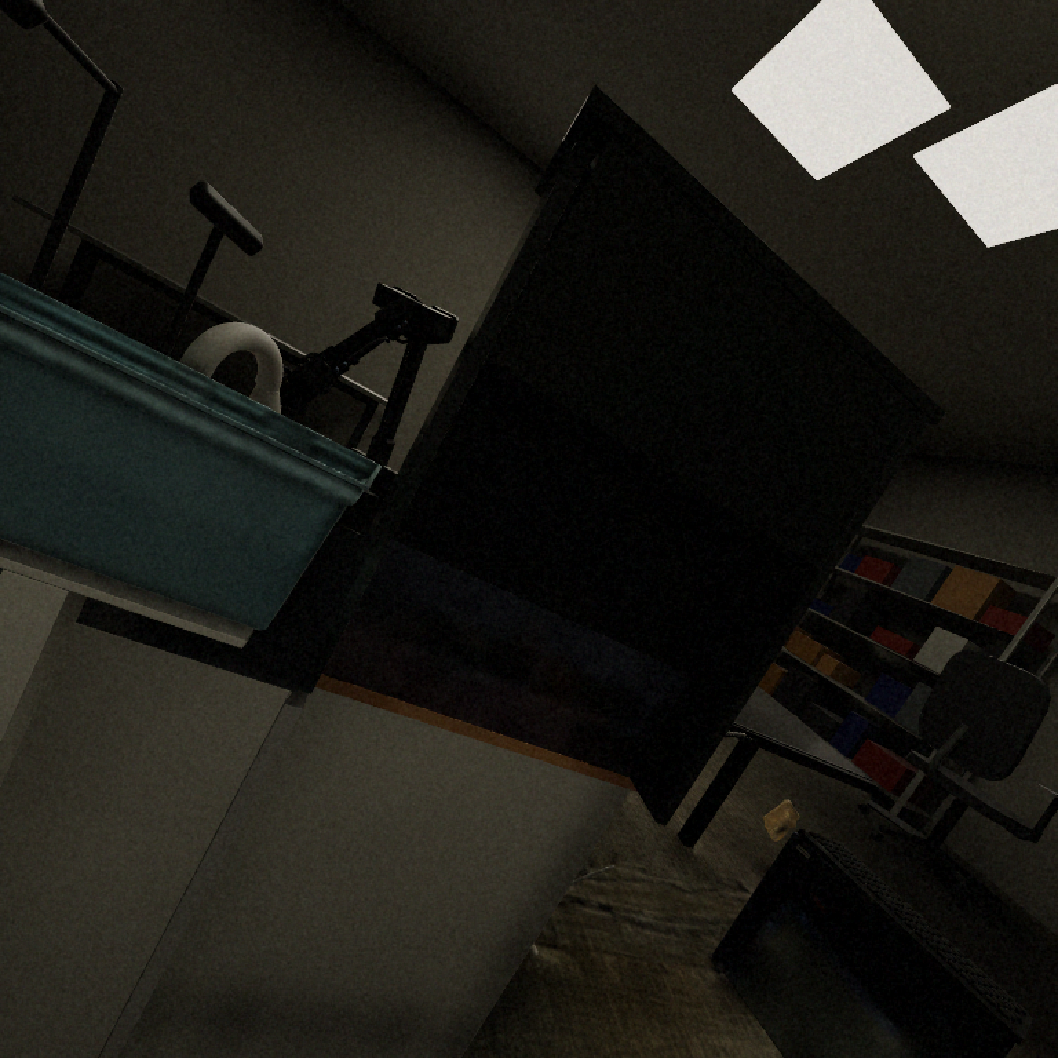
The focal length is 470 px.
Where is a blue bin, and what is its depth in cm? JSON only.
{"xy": [138, 473], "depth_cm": 25.6}
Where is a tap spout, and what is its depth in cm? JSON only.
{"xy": [267, 357], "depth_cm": 38.7}
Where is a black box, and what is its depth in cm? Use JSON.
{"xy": [878, 889], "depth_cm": 98.2}
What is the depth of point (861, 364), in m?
0.359
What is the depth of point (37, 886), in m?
0.334
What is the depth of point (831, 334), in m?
0.347
